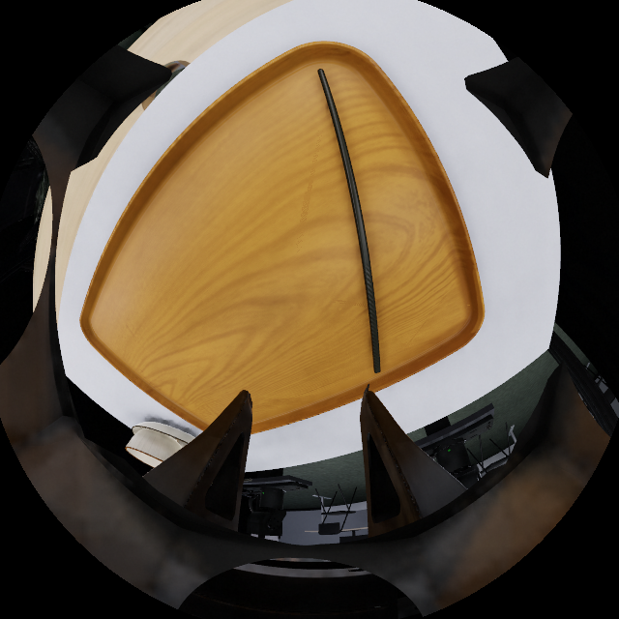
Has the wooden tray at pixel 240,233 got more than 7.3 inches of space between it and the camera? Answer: no
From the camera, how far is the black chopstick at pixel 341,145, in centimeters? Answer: 10.2 centimeters
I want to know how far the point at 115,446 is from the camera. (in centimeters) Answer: 70.0 centimeters
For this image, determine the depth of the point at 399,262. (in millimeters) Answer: 147 millimeters
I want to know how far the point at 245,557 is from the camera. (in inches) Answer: 0.3 inches
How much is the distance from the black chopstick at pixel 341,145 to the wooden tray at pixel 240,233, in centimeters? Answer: 8.3 centimeters
